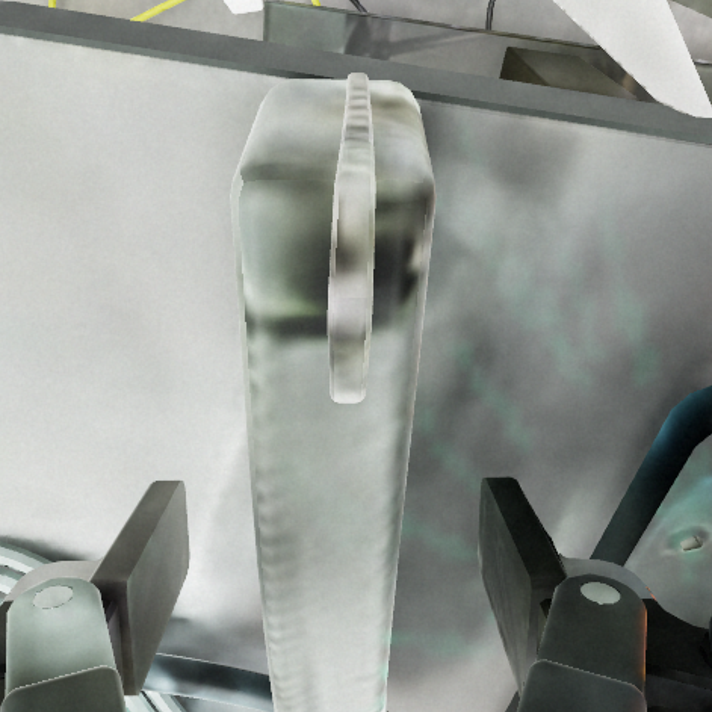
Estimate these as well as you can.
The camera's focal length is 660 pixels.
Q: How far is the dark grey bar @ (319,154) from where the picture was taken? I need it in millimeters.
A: Somewhere near 76mm.
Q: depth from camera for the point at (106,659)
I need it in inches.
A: Depth: 3.0in.
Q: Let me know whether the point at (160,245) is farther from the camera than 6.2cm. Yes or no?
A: yes
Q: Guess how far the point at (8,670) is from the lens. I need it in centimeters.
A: It's 7.6cm away.
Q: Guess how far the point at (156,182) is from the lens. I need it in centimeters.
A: Its depth is about 11.3cm.
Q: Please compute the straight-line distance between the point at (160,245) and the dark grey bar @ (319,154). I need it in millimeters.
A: I'd say 55mm.
